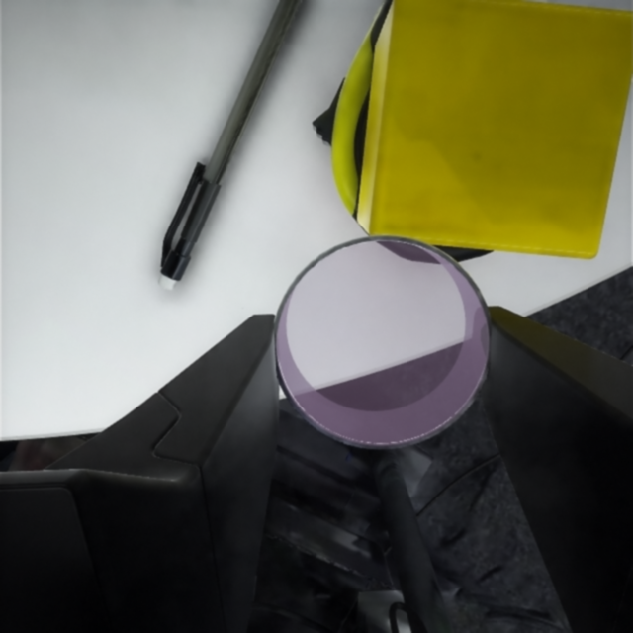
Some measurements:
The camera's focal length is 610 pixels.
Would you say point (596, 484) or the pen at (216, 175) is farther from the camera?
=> the pen at (216, 175)
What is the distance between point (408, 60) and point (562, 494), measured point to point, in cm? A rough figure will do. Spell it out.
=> nine centimetres
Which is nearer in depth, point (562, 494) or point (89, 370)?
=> point (562, 494)
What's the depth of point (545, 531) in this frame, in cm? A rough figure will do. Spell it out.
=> eight centimetres
